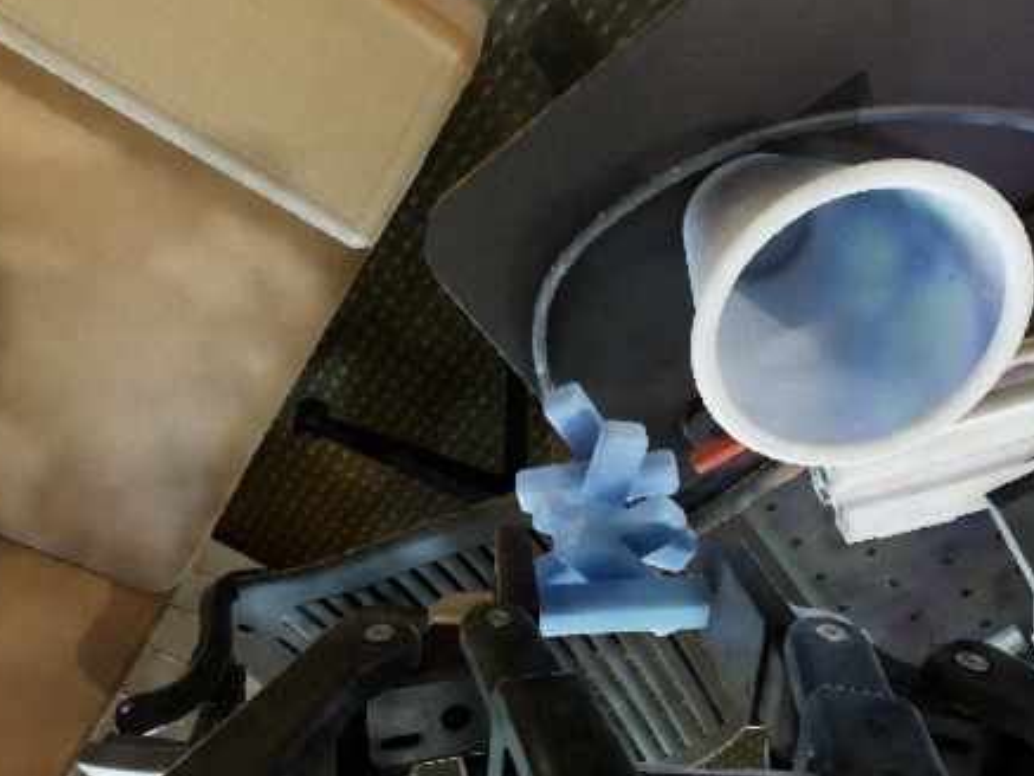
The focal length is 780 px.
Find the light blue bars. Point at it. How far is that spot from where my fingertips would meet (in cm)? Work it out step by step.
Where the fingertips would meet: at (614, 571), depth ~ 17.0 cm
Light blue bars: at (621, 597), depth ~ 16.2 cm
Forward = object depth - fingertip depth = 16.2 - 17.0 = -0.8 cm
Right of the fingertips ~ 0.0 cm
Down from the fingertips ~ 0.5 cm
Distance = sqrt(forward**2 + right**2 + down**2) = sqrt((-0.8)**2 + 0.0**2 + 0.5**2) = 0.9 cm
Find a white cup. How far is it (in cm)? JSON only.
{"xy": [923, 313], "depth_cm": 23.8}
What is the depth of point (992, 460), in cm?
30.2
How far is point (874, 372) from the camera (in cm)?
24.7
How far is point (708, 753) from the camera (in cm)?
83.9
